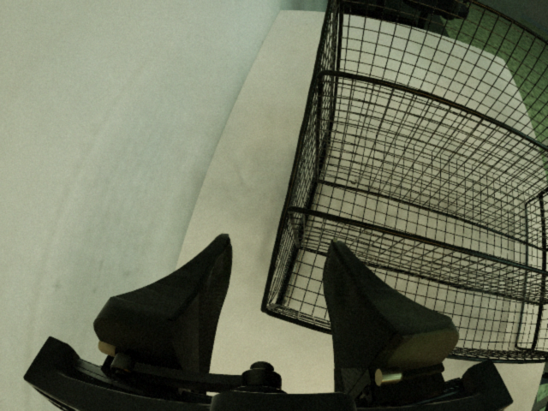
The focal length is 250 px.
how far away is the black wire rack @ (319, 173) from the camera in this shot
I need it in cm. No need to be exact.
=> 28 centimetres
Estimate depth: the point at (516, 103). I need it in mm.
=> 331 millimetres
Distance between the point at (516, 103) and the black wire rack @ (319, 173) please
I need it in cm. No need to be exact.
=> 50 centimetres
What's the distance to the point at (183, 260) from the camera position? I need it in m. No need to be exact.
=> 0.31 metres
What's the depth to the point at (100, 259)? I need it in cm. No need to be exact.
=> 18 centimetres
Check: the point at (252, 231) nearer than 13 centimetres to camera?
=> no
